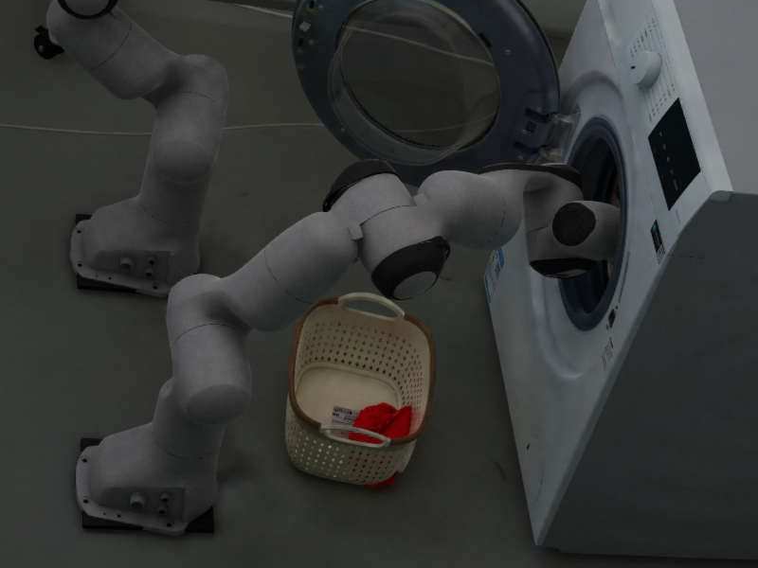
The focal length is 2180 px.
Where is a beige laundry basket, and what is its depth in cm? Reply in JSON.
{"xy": [329, 415], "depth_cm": 363.6}
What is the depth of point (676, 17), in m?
3.247
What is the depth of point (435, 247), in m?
3.113
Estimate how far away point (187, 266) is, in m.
3.752
